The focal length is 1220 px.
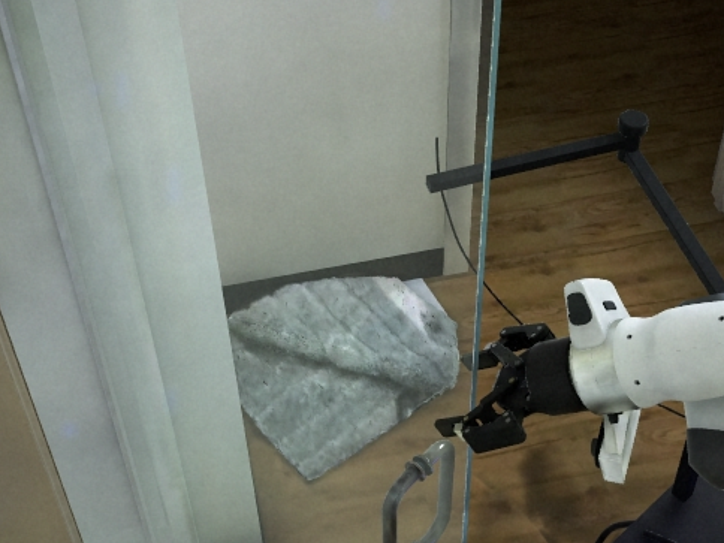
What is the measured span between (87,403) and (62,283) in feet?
1.01

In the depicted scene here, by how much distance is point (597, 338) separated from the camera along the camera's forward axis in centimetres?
114.3

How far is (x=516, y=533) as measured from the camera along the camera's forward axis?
275.6 centimetres

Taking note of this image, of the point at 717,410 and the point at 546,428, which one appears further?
the point at 546,428

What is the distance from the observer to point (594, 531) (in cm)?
275.4

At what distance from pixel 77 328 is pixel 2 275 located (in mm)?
174

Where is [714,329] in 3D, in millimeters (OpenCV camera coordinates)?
(306, 51, 1074)

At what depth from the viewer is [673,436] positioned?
293.1 centimetres

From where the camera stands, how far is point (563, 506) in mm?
2802

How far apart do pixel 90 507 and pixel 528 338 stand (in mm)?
1376

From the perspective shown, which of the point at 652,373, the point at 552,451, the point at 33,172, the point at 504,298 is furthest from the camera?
the point at 504,298

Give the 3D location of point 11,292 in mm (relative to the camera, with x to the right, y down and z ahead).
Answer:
(-563, 34, 1948)

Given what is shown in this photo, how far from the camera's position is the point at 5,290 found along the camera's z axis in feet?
6.38

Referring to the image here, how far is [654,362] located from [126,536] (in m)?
1.65

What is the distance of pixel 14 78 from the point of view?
5.476ft

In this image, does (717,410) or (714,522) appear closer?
(717,410)

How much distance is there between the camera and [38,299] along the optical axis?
1973 mm

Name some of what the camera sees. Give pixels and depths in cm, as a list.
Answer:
- black cord (648, 534): 187.4 cm
